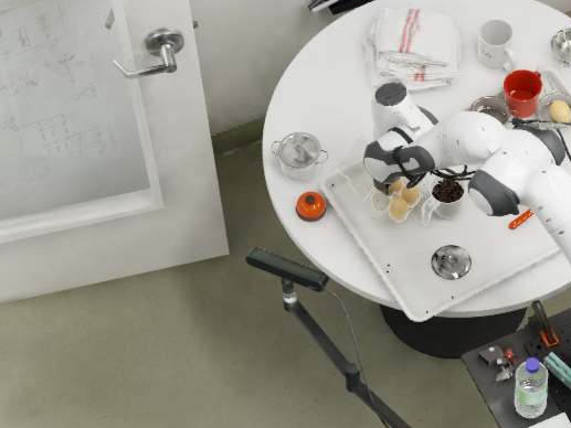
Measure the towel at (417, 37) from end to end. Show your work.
True size ≈ 20.7 cm
Endpoints: (368, 33), (453, 40)
Size in the image = √((453 − 368)² + (40 − 33)²) = 85 px
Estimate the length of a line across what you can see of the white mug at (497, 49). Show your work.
True size ≈ 12.0 cm
Endpoints: (497, 18), (497, 69)
Size in the image = 69 − 18 = 51 px
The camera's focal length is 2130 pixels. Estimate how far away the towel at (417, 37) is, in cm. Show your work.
Distance = focal length × true size ÷ size in the image = 2130 × 20.7 ÷ 85 = 518.7 cm
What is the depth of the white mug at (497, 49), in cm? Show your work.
Distance = focal length × true size ÷ size in the image = 2130 × 12.0 ÷ 51 = 501.2 cm
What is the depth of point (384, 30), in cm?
505.6
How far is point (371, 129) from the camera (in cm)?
500.4
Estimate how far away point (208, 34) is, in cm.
536.1
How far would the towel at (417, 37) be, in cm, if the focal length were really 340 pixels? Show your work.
Distance = focal length × true size ÷ size in the image = 340 × 20.7 ÷ 85 = 82.8 cm
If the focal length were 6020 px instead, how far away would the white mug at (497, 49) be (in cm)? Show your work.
Distance = focal length × true size ÷ size in the image = 6020 × 12.0 ÷ 51 = 1416.5 cm
